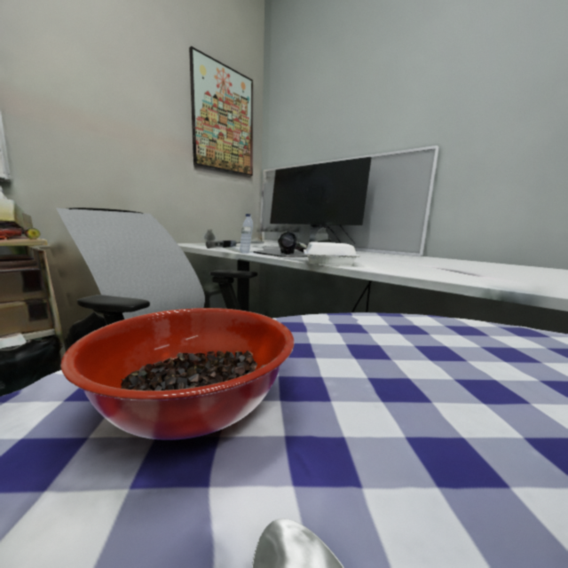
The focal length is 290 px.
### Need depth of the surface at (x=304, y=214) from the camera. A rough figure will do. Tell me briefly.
Estimated at 176 centimetres.

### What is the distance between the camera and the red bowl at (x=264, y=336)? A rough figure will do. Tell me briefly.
It's 28 centimetres away.

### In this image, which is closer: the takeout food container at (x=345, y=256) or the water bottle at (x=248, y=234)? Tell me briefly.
I'd say the takeout food container.

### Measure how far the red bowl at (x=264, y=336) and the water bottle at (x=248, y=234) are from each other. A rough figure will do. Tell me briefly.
Roughly 109 centimetres.

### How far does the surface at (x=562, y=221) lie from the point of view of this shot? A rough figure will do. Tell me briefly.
118 centimetres from the camera.

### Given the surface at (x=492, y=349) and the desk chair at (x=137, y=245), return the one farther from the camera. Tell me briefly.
The desk chair at (x=137, y=245) lies farther out.

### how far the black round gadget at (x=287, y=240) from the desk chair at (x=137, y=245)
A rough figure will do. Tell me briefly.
~64 centimetres

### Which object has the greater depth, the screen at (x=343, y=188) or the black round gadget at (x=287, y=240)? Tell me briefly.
The screen, it's more distant.

